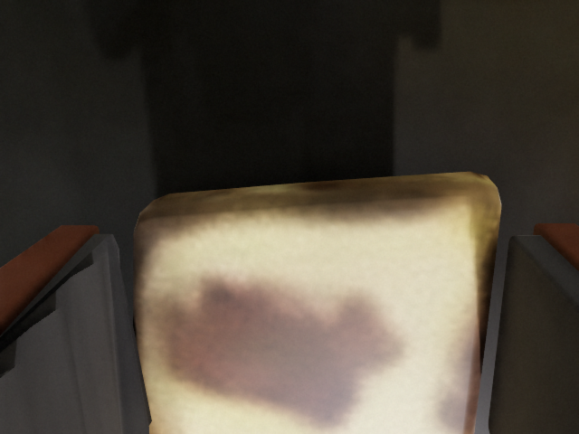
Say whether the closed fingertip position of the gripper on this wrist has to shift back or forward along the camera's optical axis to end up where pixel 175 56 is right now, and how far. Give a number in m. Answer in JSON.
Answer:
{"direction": "forward", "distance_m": 0.032}

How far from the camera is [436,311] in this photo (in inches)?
2.53

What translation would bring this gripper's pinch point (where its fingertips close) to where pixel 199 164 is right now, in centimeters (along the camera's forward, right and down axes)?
(3.7, -1.9, -2.3)

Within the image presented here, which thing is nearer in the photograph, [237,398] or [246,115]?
[237,398]

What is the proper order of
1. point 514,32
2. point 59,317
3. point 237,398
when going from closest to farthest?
point 59,317, point 237,398, point 514,32

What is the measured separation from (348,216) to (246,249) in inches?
0.46

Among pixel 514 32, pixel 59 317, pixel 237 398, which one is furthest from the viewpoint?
pixel 514 32

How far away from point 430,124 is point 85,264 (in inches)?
2.60

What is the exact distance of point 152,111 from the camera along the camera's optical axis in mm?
101

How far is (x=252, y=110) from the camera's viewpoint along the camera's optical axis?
101 mm

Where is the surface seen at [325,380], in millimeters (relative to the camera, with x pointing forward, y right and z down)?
(68, 4, 19)

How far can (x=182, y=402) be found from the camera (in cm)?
7.0

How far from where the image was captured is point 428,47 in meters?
0.097

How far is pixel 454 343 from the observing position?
0.215 ft

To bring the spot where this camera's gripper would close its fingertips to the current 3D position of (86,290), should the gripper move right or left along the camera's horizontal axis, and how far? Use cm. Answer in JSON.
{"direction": "left", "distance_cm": 2.2}

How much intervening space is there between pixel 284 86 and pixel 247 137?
0.036 ft

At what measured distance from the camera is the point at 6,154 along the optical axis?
0.104 metres

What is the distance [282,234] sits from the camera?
62 millimetres

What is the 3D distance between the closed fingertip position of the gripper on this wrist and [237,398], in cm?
1.2

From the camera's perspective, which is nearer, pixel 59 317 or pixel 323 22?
pixel 59 317

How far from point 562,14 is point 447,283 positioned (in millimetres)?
58

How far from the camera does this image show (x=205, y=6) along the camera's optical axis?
0.096m

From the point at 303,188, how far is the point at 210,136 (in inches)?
1.66

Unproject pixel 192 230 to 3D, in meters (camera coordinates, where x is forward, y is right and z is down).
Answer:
(0.062, -0.010, 0.001)

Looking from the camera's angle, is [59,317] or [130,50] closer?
[59,317]

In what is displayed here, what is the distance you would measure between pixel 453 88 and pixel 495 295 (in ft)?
0.131

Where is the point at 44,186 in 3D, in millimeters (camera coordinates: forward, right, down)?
(106, -45, -6)
